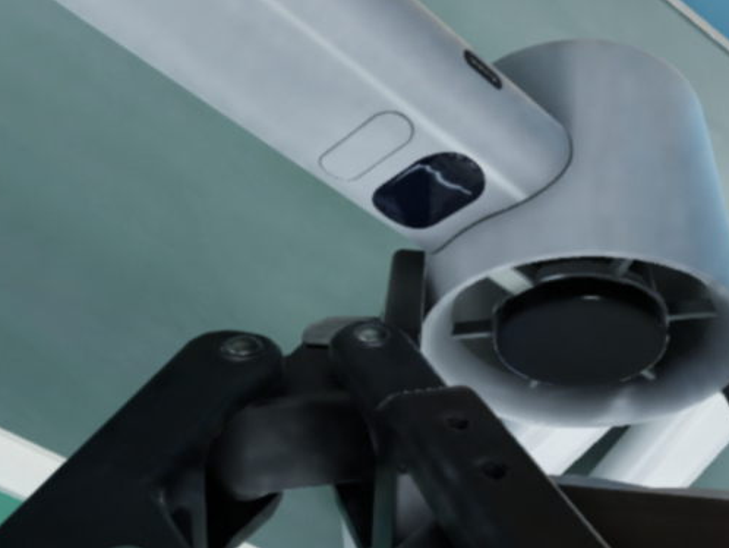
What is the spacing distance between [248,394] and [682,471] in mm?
276

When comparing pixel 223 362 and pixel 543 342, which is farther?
pixel 543 342

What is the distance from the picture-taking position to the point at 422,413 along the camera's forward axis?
0.320ft

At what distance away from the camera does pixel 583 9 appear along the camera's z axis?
271mm

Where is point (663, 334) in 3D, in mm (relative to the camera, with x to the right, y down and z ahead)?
(52, 10, 148)

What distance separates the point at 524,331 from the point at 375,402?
0.053 meters

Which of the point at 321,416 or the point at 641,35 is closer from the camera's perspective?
the point at 321,416

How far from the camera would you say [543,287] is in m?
0.146

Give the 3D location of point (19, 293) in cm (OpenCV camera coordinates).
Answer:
(-13.6, 0.8, 33.9)

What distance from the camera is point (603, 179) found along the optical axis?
0.139 metres

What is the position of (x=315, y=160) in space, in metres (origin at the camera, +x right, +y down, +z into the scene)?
(-0.008, -0.018, 0.137)

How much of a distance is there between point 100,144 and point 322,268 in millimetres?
92

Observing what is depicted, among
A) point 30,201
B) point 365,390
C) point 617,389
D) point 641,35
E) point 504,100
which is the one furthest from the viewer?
point 30,201

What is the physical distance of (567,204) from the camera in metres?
0.137

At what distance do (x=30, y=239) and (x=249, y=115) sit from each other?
223 millimetres

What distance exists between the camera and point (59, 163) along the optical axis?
1.004ft

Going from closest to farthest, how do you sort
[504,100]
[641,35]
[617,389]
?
[504,100]
[617,389]
[641,35]

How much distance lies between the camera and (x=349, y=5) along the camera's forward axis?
11.8cm

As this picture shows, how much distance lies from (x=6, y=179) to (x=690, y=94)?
24.1 cm

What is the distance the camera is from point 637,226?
13.3 cm

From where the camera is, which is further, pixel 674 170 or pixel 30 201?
pixel 30 201

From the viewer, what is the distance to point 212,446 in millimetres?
121
